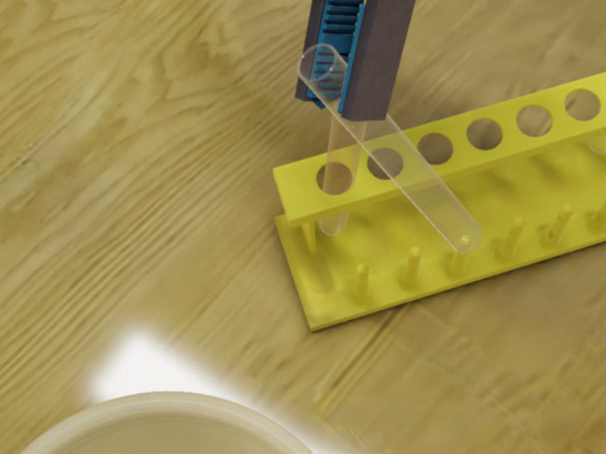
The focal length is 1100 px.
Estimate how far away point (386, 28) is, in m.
0.449
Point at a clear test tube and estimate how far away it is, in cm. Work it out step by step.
Pixel: (417, 174)
Edge pixels: (376, 163), (406, 136)
Apparent size = sqrt((406 - 376)**2 + (163 - 136)**2) = 40 px
Actual size ~ 1.8 cm
Depth = focal length * actual size / apparent size = 1100 * 1.8 / 40 = 49.5 cm
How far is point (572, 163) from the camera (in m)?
0.737
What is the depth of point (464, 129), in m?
0.663
